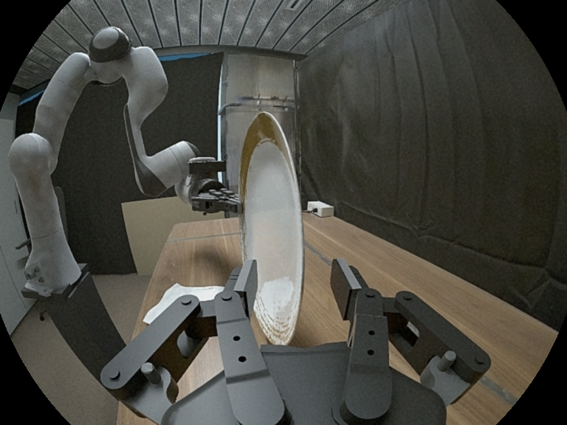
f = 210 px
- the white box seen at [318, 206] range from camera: 953 mm
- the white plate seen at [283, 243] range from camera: 191 mm
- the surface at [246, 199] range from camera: 331 mm
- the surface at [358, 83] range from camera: 659 mm
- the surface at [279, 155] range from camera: 185 mm
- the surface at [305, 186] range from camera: 1154 mm
